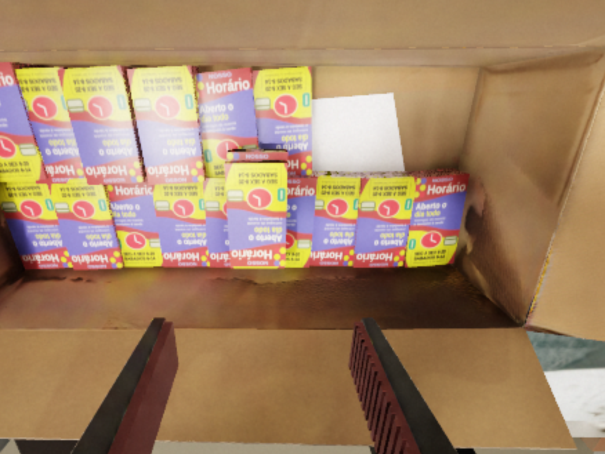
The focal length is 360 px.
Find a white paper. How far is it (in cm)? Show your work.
Location: (350, 142)
Edges: (356, 96), (358, 170)
Apparent size = √((358 - 356)² + (170 - 96)²) = 74 px
Physical size ≈ 6.6 cm
Depth = focal length × physical size / apparent size = 360 × 6.6 / 74 = 32.1 cm
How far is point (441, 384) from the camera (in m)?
0.252
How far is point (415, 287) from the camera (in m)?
0.336
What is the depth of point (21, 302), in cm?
31.3
